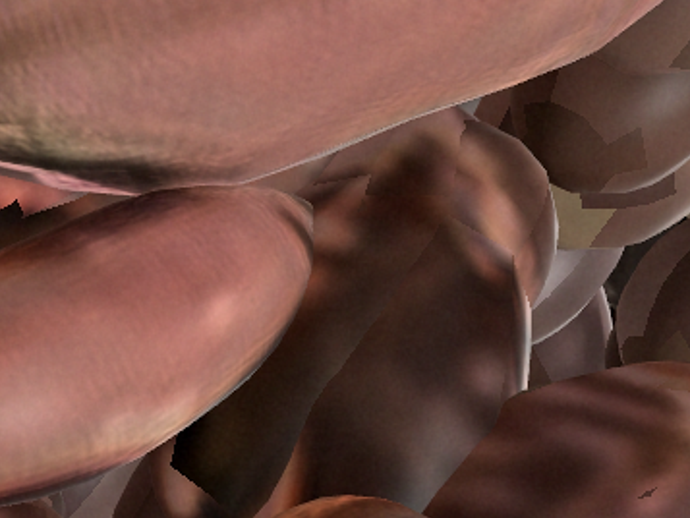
Is the reddish sweet potato near [138, 352] farther from the camera than the spot at [538, 196], or is it the other way around? -> The spot at [538, 196].
What depth does the camera see the spot at [47, 460] at? I need it in centimetres. -> 13.5 centimetres.
How far does the spot at [472, 128] lie from the point of view of this shot? I need it in centimetres. -> 20.5 centimetres.
